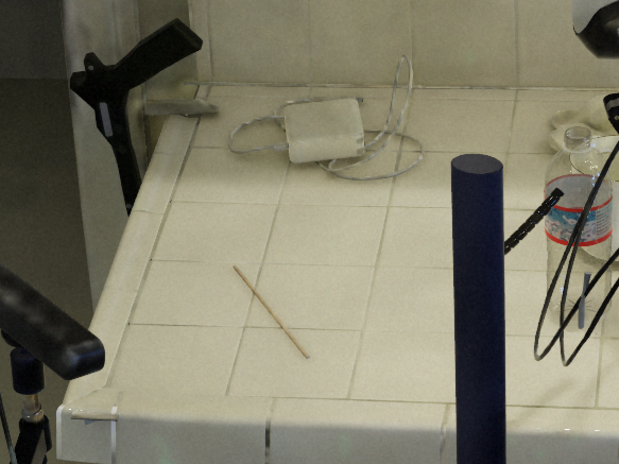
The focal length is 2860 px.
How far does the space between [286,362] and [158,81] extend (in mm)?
578

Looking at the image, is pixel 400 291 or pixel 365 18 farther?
pixel 365 18

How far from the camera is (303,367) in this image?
263.1cm

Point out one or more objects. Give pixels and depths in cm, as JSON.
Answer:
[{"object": "charger cable", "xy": [422, 152], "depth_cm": 294.3}, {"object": "white power adapter", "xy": [341, 118], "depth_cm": 295.5}]

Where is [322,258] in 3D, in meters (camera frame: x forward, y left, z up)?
(2.788, -0.012, -0.026)

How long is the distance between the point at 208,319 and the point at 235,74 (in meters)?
0.46

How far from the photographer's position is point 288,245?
281.1 cm

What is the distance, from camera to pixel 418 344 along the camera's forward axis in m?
2.65

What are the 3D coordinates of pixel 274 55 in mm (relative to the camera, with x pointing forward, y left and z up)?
(3076, 38, 189)

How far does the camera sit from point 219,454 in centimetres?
257.9

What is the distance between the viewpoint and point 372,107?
119.55 inches

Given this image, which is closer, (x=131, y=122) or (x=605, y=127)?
(x=605, y=127)

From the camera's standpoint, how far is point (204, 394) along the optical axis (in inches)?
102.50

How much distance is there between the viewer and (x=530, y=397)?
2.57 m

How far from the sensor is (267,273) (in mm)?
2771

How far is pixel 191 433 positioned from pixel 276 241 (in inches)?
12.11

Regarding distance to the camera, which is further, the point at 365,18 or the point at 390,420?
the point at 365,18

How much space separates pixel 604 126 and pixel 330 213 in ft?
1.01
